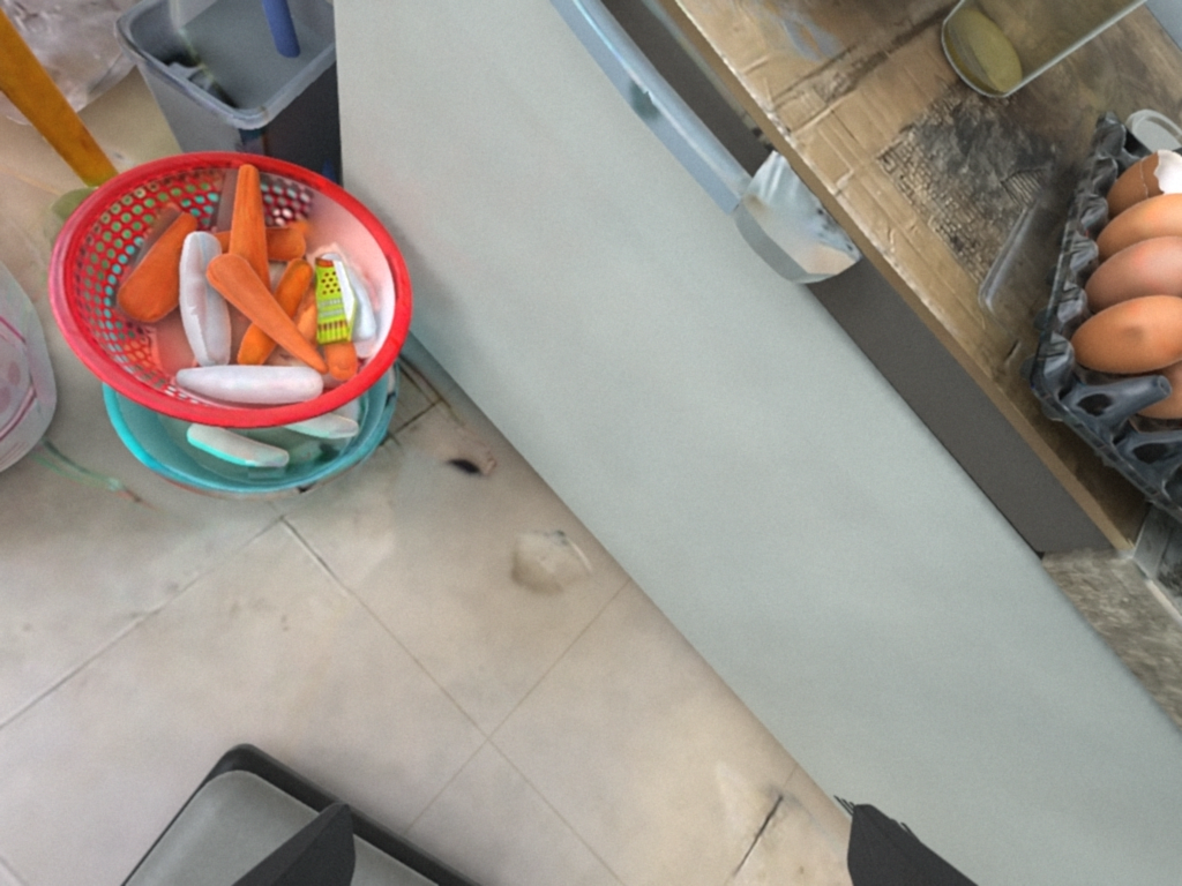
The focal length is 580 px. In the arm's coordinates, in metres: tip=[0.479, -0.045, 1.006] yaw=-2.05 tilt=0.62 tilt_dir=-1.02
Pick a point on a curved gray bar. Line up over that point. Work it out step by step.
Curved gray bar: pixel (593, 17)
Going straight down, the gripper lands at: (393, 633)
Offset right in the picture ~ 0.047 m
Offset up in the picture ~ 0.367 m
Picture right, in the arm's axes = (cos(yaw), sin(yaw)) = (cos(-2.05), sin(-2.05)) = (-0.461, -0.887)
Picture up, in the arm's axes = (-sin(yaw), cos(yaw)) = (0.887, -0.461)
Move = offset right * picture right + offset up * picture up = 0.047 * (-0.461, -0.887) + 0.367 * (0.887, -0.461) = (0.304, -0.211) m
Goal = tip + move = (0.479, -0.045) + (0.304, -0.211) = (0.783, -0.256) m
Distance to move = sqrt(0.304**2 + (-0.211)**2) = 0.370 m
Already lined up (within 0.02 m)? 0.370 >= 0.02, so no
